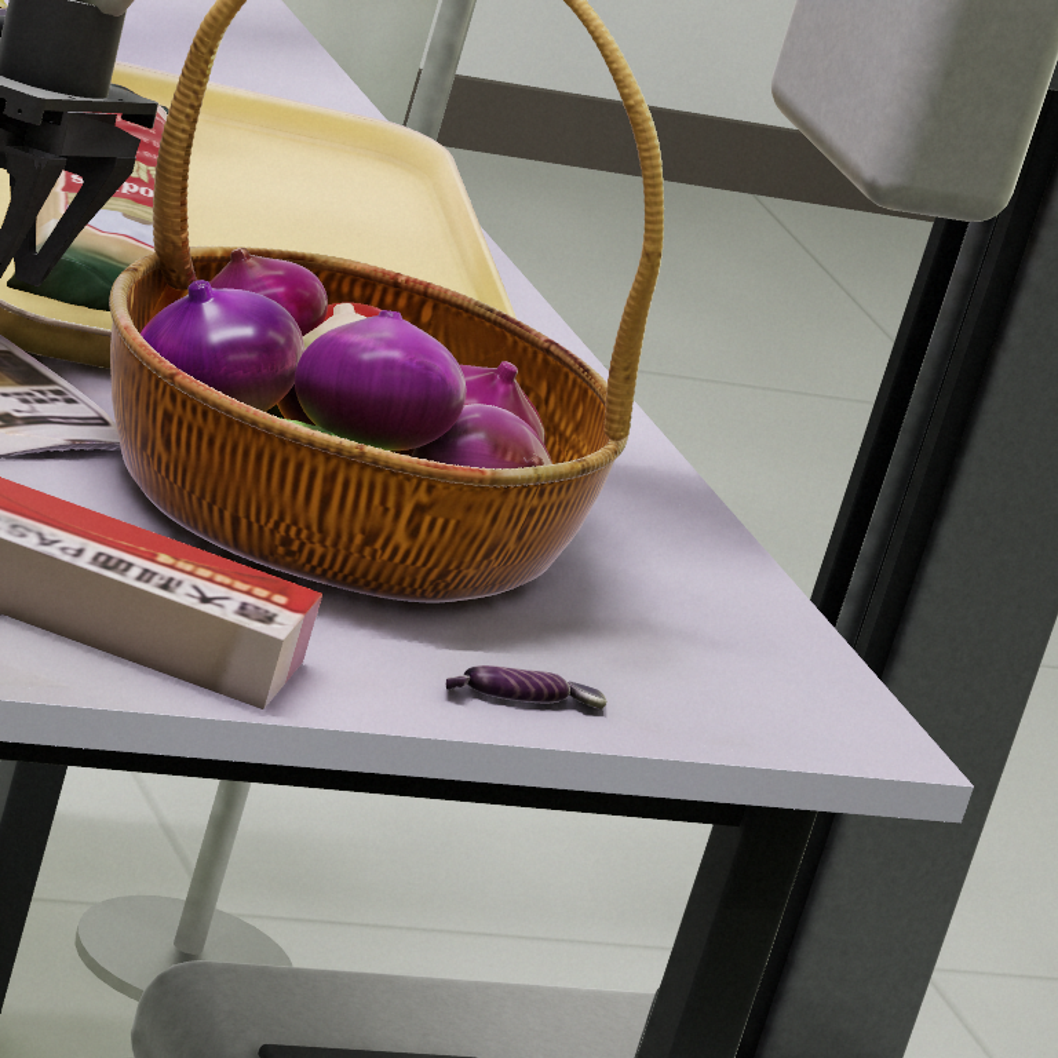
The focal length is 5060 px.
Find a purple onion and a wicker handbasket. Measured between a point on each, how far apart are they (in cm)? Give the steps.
Purple onion: pixel (376, 391), depth ≈ 235.8 cm
Wicker handbasket: pixel (408, 544), depth ≈ 237.1 cm
Difference in the image plane ≈ 7.2 cm
Depth difference = 237.1 - 235.8 = 1.3 cm
Total distance = √(difference in the image plane² + depth difference²) = √(7.2² + 1.3²) = 7.3 cm
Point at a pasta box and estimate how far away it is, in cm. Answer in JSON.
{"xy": [172, 605], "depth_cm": 224.5}
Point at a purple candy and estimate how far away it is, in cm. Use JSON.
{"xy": [543, 689], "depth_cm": 234.1}
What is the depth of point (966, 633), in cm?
296.9
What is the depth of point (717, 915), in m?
2.45
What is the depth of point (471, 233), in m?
2.87
